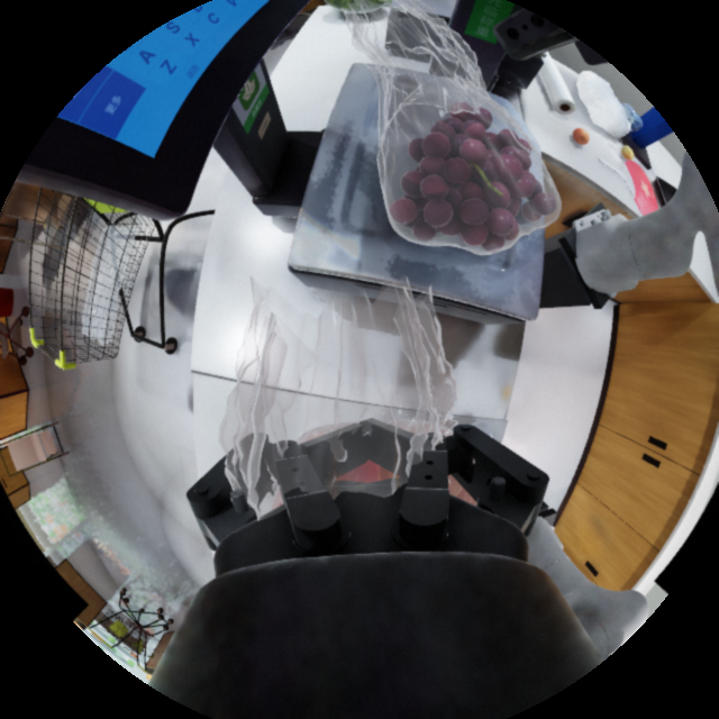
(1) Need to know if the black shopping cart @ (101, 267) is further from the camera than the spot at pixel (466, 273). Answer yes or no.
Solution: yes
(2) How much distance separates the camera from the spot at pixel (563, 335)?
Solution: approx. 1.207 meters
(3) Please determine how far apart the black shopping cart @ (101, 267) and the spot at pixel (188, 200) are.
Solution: approx. 1.205 meters
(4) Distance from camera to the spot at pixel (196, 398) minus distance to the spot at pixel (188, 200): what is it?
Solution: approx. 0.349 meters
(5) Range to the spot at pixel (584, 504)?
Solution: approx. 1.121 meters
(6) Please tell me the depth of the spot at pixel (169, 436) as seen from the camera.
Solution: approx. 1.305 meters
